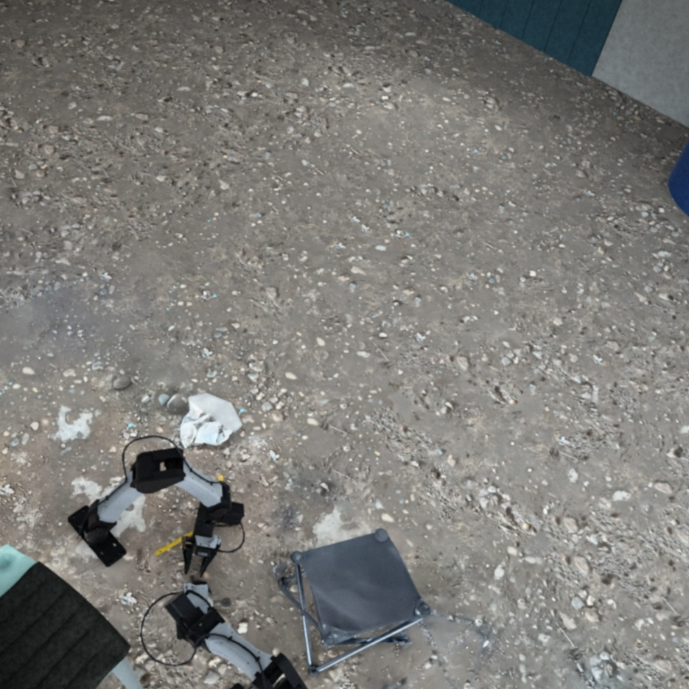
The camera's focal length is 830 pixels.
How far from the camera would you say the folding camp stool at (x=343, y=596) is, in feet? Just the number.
7.3
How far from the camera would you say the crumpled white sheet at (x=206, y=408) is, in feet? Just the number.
8.8
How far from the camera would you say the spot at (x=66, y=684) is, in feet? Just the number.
6.1
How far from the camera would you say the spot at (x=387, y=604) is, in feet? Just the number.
7.3
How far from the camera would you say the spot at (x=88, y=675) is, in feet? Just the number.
6.1
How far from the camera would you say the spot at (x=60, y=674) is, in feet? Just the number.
6.1
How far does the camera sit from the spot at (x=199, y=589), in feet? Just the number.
6.9
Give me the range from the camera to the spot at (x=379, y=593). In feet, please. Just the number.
7.3
